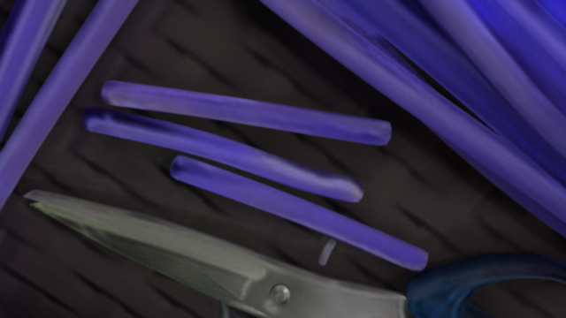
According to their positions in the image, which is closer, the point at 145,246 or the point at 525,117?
the point at 525,117

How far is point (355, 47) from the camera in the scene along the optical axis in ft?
0.52

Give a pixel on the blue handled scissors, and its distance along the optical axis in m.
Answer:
(229, 277), 0.181 m

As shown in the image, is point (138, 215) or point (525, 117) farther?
point (138, 215)

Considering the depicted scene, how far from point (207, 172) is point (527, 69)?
0.08 meters

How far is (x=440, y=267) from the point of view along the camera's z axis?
18.2 centimetres

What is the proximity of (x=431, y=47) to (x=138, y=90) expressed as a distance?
74 millimetres

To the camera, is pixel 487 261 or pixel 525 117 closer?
pixel 525 117

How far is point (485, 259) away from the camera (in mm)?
179

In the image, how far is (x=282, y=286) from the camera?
0.591 feet

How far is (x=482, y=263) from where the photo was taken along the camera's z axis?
0.18 meters

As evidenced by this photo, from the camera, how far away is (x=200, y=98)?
171mm

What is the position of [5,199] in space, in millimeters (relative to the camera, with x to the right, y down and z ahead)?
(-74, 11, 179)

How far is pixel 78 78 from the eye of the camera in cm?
16.9

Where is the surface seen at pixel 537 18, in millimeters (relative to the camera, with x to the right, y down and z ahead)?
(55, -30, 144)

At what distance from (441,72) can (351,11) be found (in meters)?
0.03

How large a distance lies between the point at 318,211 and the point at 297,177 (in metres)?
0.01

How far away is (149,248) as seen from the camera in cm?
18.0
